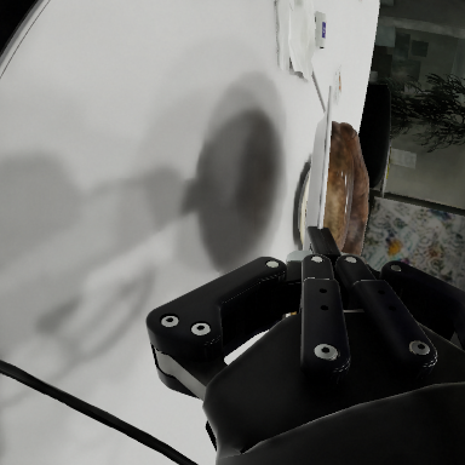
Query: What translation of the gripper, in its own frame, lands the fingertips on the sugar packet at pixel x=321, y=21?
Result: Right 0.044 m, then up 0.194 m, then forward 0.265 m.
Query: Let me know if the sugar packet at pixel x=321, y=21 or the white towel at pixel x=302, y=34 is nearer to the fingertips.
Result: The white towel.
